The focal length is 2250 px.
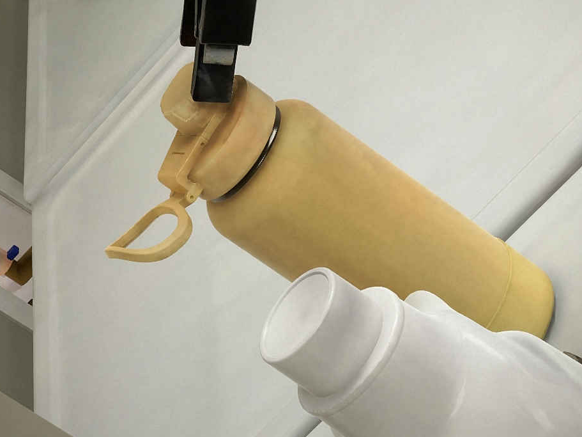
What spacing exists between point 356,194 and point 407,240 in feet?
0.138

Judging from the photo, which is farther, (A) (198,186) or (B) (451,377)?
(A) (198,186)

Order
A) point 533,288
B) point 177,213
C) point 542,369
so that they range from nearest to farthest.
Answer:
point 542,369 → point 177,213 → point 533,288

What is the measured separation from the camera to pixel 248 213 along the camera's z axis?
4.109 ft

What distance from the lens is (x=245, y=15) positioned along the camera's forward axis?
117.0 centimetres

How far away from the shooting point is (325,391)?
905 millimetres

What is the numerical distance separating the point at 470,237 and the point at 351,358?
0.425 m

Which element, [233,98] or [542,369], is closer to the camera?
[542,369]

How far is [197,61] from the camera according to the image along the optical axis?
47.61 inches

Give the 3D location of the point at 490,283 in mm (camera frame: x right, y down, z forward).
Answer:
(116, 38, 1308)

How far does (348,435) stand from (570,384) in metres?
0.092

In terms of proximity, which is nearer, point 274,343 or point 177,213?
point 274,343

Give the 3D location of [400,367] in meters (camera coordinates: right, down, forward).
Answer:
(0.044, 0.059, 0.897)

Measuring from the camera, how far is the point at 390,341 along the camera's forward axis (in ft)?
2.933

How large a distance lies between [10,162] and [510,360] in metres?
1.655

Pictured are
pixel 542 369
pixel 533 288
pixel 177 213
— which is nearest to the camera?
pixel 542 369

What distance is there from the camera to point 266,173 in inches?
49.11

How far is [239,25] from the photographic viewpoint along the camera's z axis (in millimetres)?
1173

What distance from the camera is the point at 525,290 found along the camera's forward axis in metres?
1.322

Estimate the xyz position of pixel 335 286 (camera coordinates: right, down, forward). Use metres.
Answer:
(0.018, 0.027, 0.897)

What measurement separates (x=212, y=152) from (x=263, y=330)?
0.330 meters

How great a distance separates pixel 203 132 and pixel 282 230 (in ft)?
0.230

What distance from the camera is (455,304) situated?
1298mm
